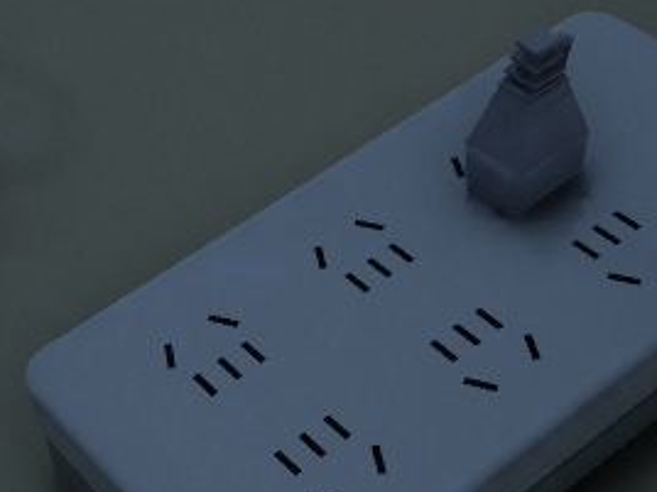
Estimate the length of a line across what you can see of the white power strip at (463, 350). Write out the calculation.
Real size ≈ 9.0 cm
Edge pixels: (321, 171), (571, 485)
Size in pixels = √((571 - 321)² + (485 - 171)²) = 401 px
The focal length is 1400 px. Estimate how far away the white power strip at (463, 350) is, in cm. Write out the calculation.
Depth = focal length · real size / size in pixels = 1400 · 9.0 / 401 = 31.4 cm
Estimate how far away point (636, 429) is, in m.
0.297
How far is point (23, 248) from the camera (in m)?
0.365
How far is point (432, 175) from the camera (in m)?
0.320
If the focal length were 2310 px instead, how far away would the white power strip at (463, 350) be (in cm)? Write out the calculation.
Depth = focal length · real size / size in pixels = 2310 · 9.0 / 401 = 51.8 cm
